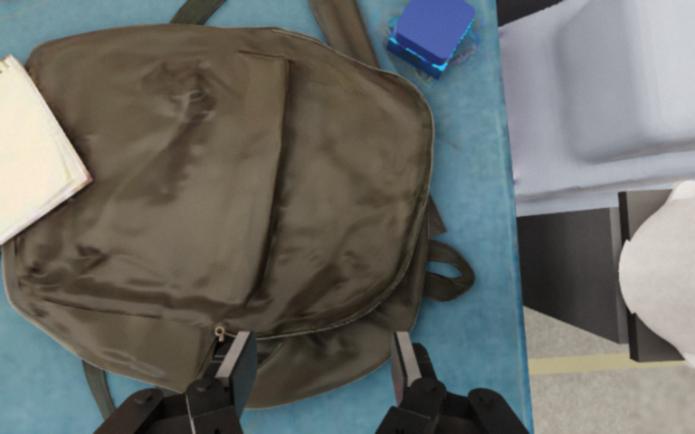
Q: What distance is the blue box at pixel x=431, y=23 from the camera at?
A: About 15.4 in
Q: Checking: how far is the blue box at pixel x=431, y=23 from the surface at x=269, y=135?
A: About 7.3 in
Q: Pick the nearer of the surface at x=423, y=51 and the surface at x=563, y=280.
A: The surface at x=423, y=51
Q: Check whether the distance from the camera to the surface at x=607, y=288 exceeds 40 in. (yes/no)
A: No
Q: Give the depth of the surface at x=388, y=322 relative to the camera.
A: About 15.9 in
Q: is the camera less than 40 in away from the surface at x=269, y=135
(yes/no)
A: Yes
